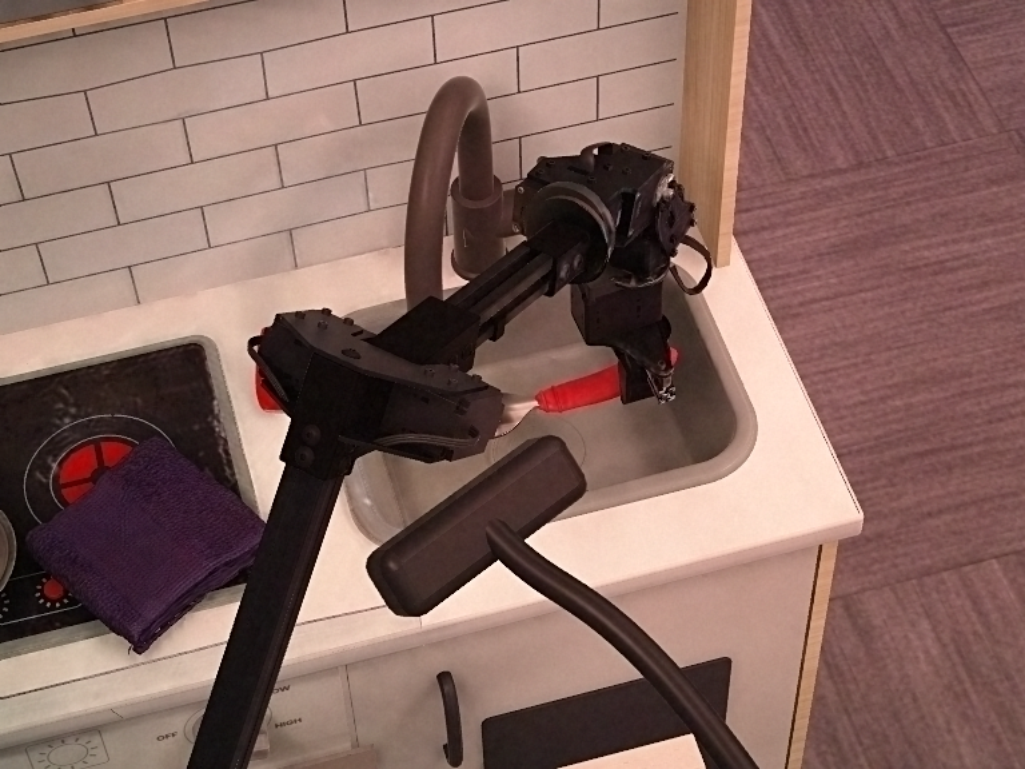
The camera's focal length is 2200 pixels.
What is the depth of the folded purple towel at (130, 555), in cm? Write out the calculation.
Real span ≈ 10.3 cm
Edges: (77, 599), (219, 483)
Span in pixels = √((219 − 77)² + (599 − 483)²) = 183 px
Distance = focal length × real span ÷ span in pixels = 2200 × 10.3 ÷ 183 = 123.8 cm
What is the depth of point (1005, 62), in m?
2.400
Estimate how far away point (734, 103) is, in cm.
126.0
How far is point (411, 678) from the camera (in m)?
1.266
